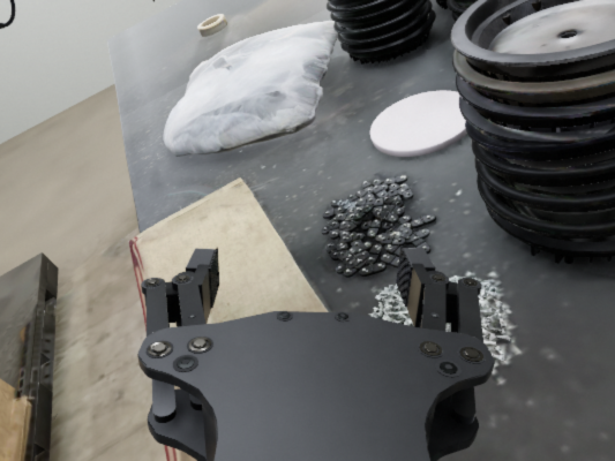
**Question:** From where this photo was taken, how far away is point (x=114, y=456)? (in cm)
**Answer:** 149.0 centimeters or so.

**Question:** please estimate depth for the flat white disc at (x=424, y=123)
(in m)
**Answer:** Close to 0.517 meters.

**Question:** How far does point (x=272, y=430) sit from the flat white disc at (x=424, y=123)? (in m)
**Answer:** 0.470 meters or so.

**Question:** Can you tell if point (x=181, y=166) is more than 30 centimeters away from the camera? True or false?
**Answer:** true

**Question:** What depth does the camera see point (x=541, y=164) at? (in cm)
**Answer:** About 30.8 centimeters.

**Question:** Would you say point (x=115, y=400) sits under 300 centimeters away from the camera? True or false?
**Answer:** true

